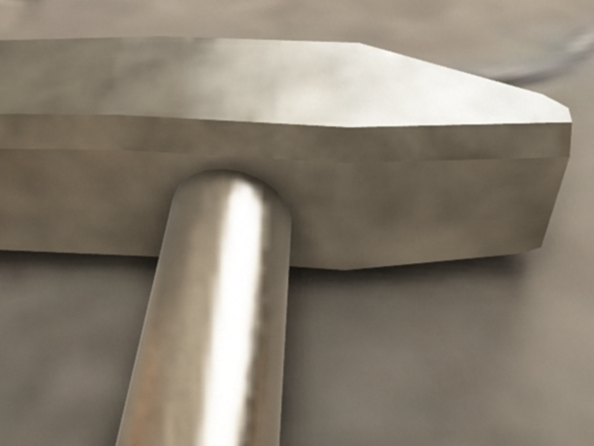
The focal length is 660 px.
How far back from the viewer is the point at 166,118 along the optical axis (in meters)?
0.081

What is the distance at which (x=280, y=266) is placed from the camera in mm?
76

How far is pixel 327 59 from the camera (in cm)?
8.9

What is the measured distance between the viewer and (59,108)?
0.084 m

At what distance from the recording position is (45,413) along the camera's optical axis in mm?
82

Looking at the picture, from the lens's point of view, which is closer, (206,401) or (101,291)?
(206,401)

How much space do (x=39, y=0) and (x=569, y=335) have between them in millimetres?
139

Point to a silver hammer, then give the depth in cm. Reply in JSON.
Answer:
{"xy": [398, 173], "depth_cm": 8.0}

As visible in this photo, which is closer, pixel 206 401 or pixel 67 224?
pixel 206 401

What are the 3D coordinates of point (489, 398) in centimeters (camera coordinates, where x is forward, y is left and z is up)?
(8.1, -2.4, -2.2)

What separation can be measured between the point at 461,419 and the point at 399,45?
0.089m

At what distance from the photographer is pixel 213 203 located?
0.255ft

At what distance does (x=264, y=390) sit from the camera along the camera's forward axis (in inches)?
2.52

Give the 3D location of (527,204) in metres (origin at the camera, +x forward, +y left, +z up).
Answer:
(0.084, -0.030, 0.002)

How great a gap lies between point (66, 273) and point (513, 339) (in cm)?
6.4

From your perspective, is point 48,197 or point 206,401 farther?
point 48,197

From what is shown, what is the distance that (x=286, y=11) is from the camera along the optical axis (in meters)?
0.154

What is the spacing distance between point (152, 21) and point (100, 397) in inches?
3.79
